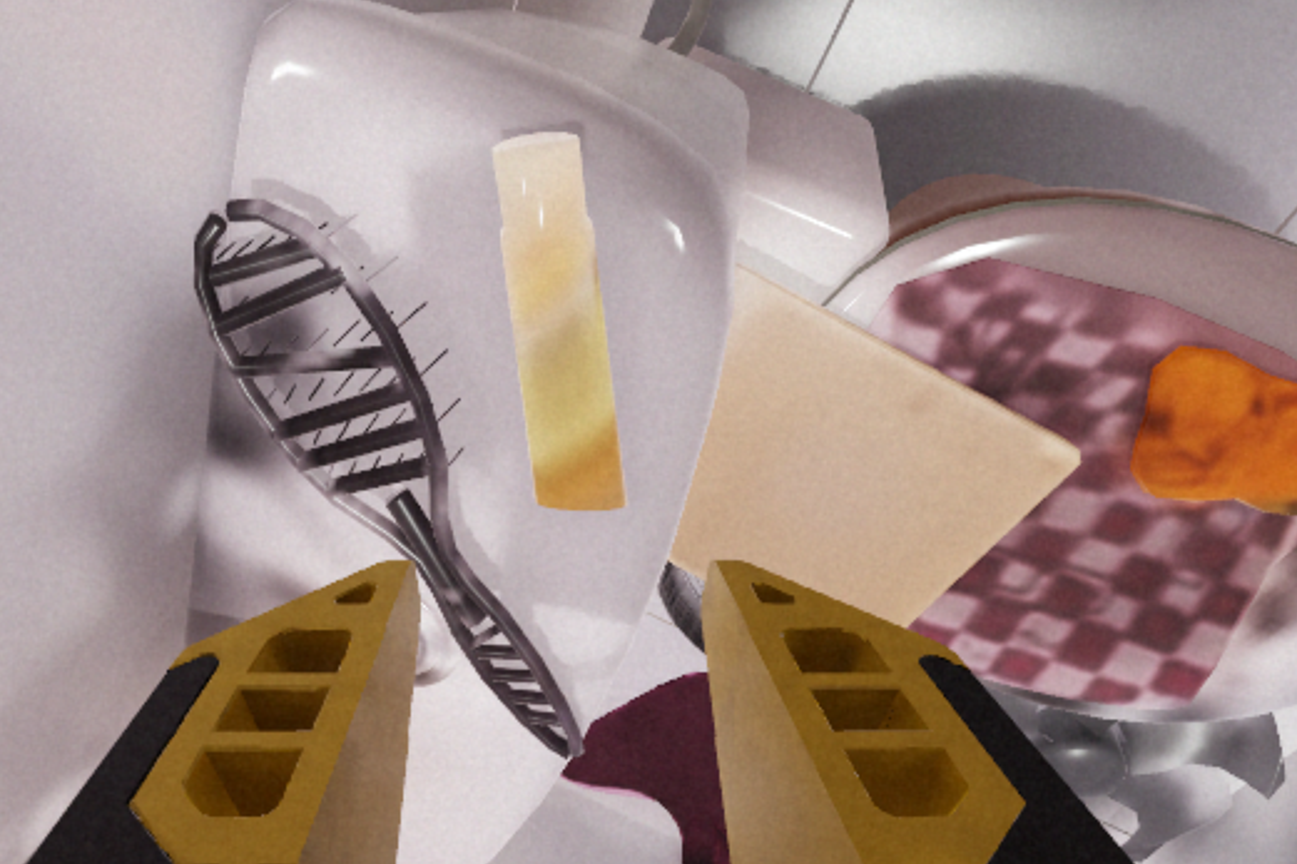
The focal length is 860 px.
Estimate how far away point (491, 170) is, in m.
0.221
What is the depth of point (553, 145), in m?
0.198
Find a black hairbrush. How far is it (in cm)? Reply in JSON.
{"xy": [434, 563], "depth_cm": 27.4}
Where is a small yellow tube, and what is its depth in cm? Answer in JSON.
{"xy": [558, 245], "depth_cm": 20.4}
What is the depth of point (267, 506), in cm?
30.8
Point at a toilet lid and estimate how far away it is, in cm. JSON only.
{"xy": [1216, 282], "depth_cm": 48.7}
